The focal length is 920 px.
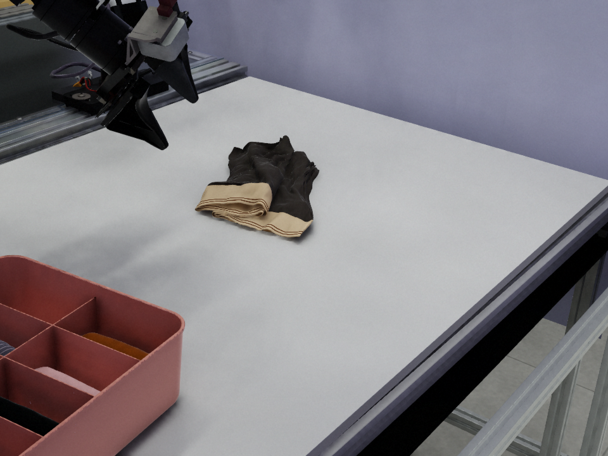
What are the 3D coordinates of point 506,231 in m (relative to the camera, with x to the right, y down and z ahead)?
(0.267, 0.005, 1.219)

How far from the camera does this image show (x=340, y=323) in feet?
3.292

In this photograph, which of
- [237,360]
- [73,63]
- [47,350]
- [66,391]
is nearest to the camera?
[66,391]

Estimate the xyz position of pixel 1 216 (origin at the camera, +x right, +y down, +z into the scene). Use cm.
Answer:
(-38.6, -1.4, 118.6)

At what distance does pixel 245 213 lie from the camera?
1.202 meters

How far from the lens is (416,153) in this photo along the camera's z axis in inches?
56.77

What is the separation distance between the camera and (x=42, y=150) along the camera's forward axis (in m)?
1.381

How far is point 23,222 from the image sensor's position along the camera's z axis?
1175 millimetres

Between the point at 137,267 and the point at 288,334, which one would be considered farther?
the point at 137,267

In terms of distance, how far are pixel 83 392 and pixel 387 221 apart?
0.562 metres

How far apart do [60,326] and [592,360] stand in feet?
5.666

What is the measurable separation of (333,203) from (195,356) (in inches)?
15.67

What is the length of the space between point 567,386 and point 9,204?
94.6 centimetres

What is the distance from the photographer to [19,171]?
1.312 meters

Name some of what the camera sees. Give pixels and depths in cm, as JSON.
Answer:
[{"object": "dark grey underwear", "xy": [248, 196], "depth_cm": 121.3}]

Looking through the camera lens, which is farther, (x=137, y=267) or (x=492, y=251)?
(x=492, y=251)

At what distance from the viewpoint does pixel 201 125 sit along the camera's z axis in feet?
4.934

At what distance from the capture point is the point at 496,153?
1458 mm
